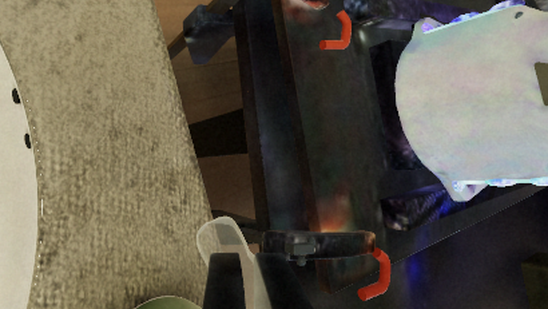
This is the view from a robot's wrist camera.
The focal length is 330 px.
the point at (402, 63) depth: 33.1 cm
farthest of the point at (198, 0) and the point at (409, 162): the point at (198, 0)
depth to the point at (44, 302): 17.8 cm
